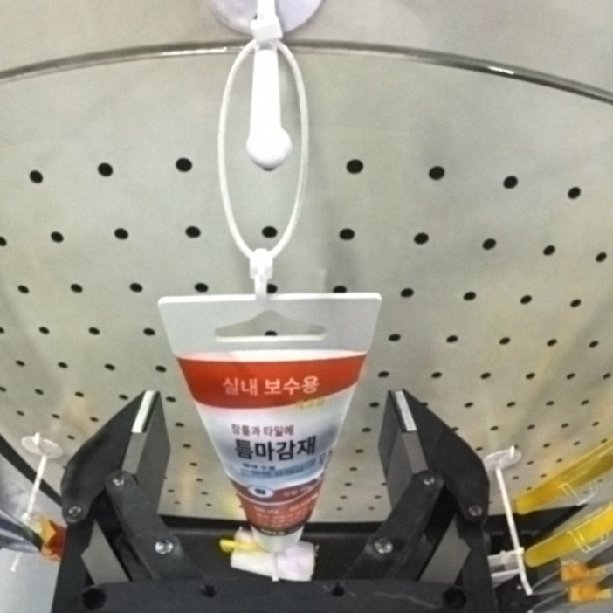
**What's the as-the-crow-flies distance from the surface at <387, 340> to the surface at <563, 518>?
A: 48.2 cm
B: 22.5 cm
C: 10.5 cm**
A

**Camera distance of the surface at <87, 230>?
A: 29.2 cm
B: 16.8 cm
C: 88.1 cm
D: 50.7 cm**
B

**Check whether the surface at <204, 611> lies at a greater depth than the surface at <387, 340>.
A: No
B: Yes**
A

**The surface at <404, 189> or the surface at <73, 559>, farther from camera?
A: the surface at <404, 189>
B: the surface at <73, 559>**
A

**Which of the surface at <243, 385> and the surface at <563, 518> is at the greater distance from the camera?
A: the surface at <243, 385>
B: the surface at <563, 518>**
B

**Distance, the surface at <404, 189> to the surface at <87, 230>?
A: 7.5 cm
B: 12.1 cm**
B

